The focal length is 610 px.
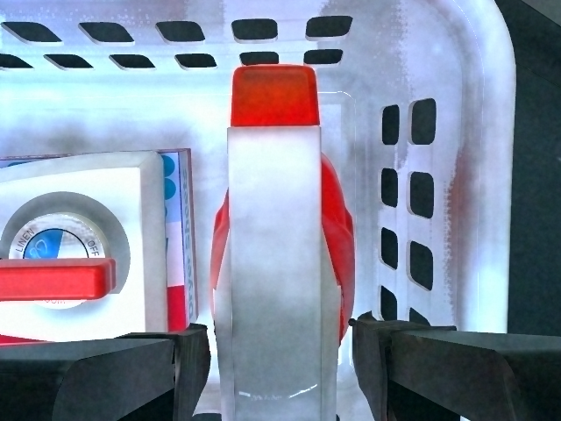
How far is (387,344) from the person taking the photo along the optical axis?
11.5 centimetres

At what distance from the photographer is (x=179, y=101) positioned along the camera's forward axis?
278 millimetres

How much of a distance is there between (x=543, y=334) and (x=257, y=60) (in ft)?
0.616

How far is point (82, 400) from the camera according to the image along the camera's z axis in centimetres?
7.2

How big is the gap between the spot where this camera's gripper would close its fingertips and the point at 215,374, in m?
0.157

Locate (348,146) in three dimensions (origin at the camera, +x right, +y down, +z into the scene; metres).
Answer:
(0.031, -0.029, 0.280)

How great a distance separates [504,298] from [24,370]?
0.144 meters

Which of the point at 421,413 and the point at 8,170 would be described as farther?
the point at 8,170

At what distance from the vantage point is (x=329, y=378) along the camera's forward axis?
0.420 ft

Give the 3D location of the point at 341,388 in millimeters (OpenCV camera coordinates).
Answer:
(29, 84, 288)

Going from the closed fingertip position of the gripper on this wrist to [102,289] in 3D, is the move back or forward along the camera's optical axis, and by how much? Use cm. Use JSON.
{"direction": "forward", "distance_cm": 3.8}

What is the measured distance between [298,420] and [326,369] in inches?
0.80

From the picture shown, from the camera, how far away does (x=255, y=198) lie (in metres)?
0.102

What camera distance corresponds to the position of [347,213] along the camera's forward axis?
0.201 metres

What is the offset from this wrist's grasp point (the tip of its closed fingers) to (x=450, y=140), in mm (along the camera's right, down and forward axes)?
(52, -51, 43)

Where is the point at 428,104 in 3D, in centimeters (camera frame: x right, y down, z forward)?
(6.8, -4.9, 28.3)

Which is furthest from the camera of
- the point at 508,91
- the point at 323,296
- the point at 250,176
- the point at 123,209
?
the point at 123,209

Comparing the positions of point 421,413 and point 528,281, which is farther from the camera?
point 528,281

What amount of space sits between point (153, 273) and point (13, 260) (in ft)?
0.188

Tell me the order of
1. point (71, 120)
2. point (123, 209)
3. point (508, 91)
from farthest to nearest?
point (71, 120)
point (123, 209)
point (508, 91)

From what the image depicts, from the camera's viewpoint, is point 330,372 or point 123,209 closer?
point 330,372

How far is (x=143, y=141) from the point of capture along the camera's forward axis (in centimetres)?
27.9

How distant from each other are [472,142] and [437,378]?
100mm

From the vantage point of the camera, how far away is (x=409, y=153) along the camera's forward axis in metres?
0.223

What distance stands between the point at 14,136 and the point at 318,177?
0.220 meters

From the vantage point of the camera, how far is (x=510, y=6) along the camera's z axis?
0.279 m

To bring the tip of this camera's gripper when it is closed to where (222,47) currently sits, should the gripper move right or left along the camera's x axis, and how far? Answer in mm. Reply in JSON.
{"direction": "left", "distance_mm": 21}
